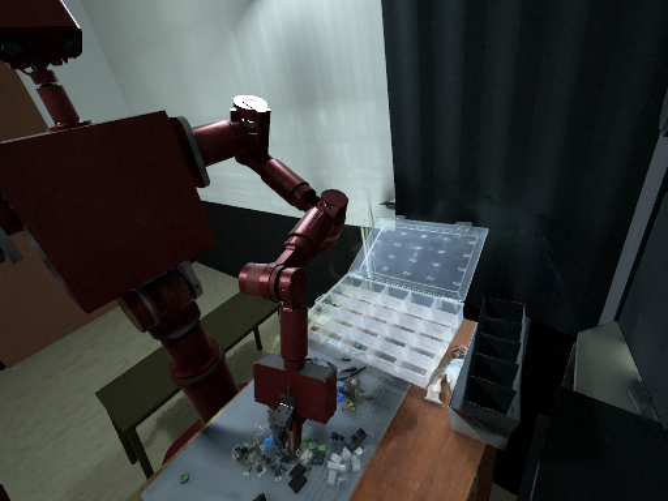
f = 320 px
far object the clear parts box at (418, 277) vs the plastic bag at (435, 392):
the clear parts box
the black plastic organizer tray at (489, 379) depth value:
597 mm
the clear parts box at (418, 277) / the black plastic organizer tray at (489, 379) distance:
326 mm
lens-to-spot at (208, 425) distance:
639 mm
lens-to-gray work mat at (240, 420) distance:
638 mm
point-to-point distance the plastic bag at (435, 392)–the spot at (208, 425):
456 mm
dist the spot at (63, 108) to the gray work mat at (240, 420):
656 mm
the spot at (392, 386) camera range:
650 mm
